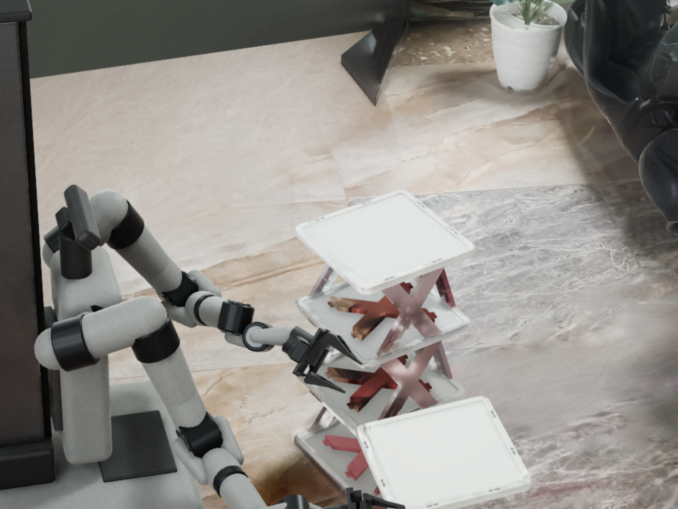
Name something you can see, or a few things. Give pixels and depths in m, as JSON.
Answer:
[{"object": "white plastic shelf tray", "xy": [476, 455], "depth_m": 3.724}, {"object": "dark grey wedge", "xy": [373, 93], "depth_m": 5.668}]

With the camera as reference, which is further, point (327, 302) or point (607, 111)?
point (607, 111)

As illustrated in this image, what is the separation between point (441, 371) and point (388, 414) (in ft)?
0.713

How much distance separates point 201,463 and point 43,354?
35.8cm

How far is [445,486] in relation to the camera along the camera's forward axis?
12.008 ft

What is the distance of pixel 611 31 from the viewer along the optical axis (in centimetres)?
545.0

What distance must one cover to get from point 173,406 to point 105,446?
27.5 centimetres

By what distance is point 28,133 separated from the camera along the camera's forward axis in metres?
3.589

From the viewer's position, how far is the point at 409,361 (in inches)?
171.42

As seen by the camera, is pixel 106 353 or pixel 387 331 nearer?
pixel 106 353

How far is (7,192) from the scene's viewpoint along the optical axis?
363.5 cm

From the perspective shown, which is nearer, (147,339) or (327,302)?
(147,339)

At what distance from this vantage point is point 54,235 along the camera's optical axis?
12.933ft

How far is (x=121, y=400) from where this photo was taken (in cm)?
422.2

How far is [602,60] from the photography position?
539.0 centimetres

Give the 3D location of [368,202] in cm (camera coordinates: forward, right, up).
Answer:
(418.9, 6.2, 10.8)

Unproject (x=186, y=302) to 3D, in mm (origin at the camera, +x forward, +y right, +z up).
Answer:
(4080, -310, -98)

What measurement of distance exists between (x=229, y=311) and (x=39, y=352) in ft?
1.236
